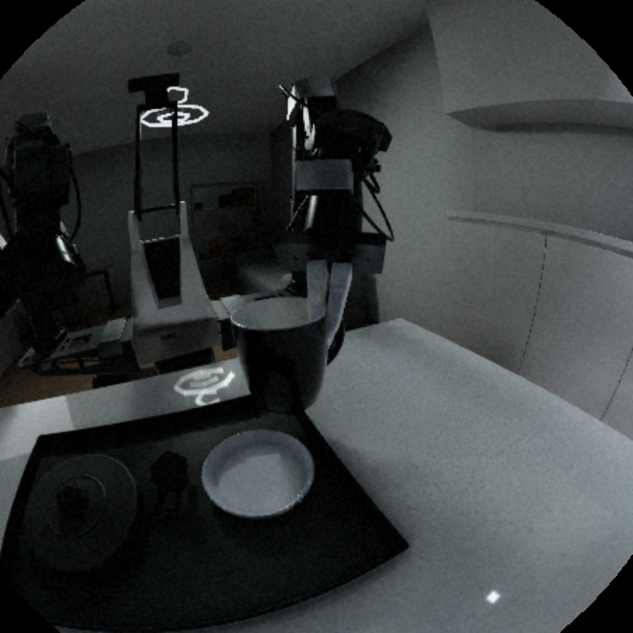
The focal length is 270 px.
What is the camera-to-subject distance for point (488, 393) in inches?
12.72

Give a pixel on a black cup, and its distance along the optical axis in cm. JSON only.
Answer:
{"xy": [292, 368], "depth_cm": 22.2}

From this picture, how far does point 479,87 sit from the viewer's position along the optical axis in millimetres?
917

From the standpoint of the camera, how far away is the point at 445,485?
7.86 inches

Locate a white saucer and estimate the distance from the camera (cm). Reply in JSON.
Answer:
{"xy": [281, 467], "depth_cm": 22.6}

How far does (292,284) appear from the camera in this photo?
26.50 inches

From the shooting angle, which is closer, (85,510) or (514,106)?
(85,510)

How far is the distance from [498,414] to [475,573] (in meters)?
0.214

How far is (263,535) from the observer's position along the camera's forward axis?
160mm

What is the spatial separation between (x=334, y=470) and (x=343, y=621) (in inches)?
5.47

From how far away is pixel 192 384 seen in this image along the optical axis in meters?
0.365

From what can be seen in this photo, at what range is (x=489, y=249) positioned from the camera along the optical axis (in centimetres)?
120.9

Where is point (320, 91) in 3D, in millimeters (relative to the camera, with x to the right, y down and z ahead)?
(9, -337, 311)

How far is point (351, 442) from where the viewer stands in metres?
0.266

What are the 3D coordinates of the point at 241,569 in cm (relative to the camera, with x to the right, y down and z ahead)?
(-5.3, 18.1, 13.0)

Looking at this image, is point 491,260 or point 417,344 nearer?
point 417,344

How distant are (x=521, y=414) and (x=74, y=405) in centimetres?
64.4

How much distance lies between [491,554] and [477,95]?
1786mm

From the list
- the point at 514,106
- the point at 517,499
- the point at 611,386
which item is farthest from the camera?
the point at 514,106
